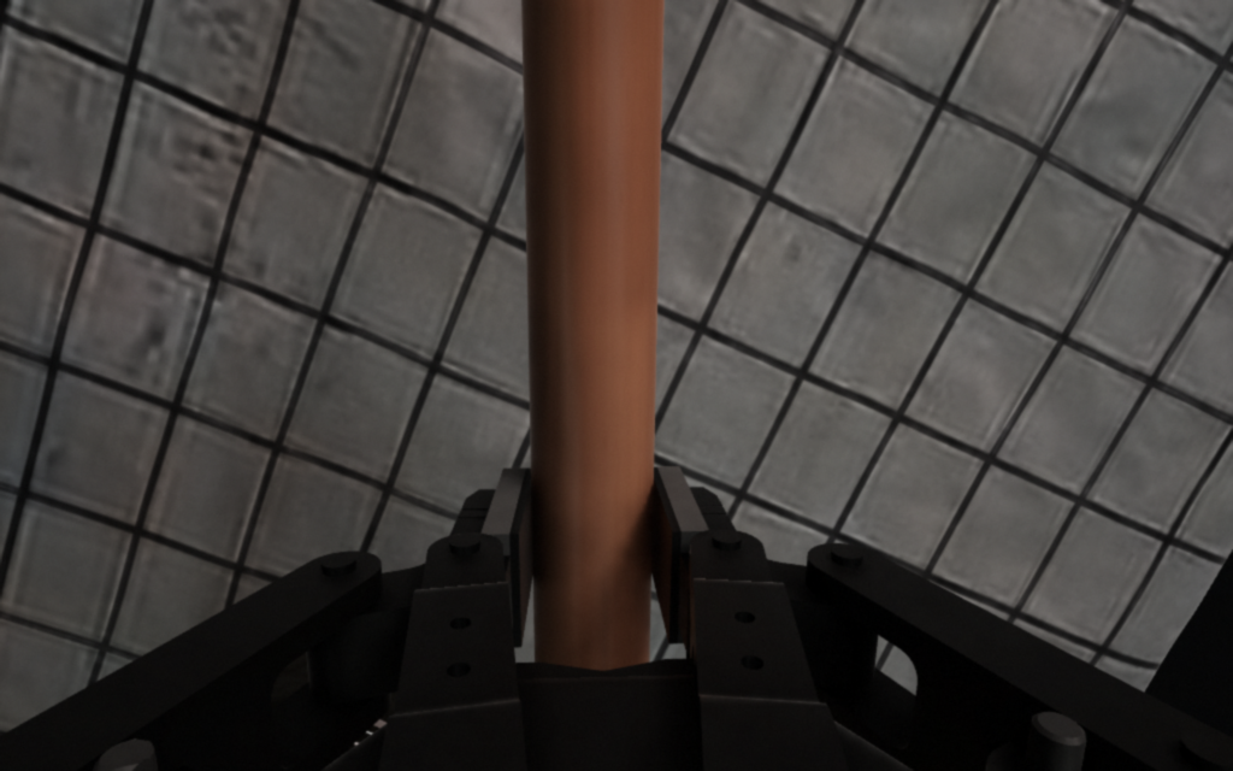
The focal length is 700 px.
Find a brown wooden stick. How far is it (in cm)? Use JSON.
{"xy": [605, 181], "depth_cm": 12.2}
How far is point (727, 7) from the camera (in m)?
0.208
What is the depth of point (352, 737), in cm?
10.3
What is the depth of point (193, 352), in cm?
22.6
